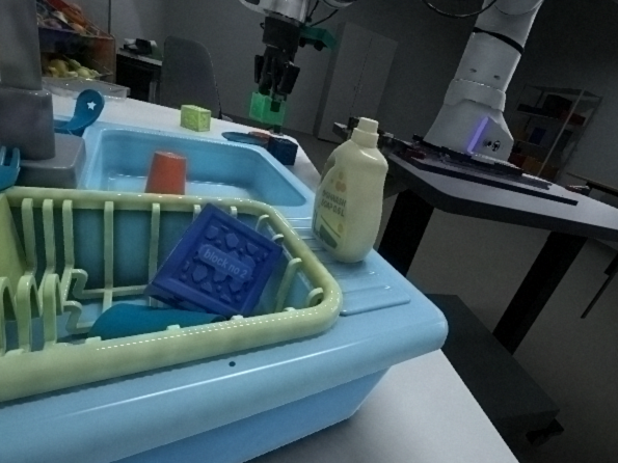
Query: Calculate the distance from the point at (178, 148) to the blue toy brush at pixel (81, 120). I need it in millimeters. Reply in plain English.
Result: It comes to 95 millimeters.
Query: how far between the point at (537, 297) and the point at (495, 399)
I need it in millimeters. Reply in plain English.
Result: They're about 366 millimeters apart.
Query: Work out how far the blue toy brush at pixel (81, 120) is from the camera's viewpoint. I need it in millimeters. Reply in plain English.
Result: 366 millimeters, roughly.
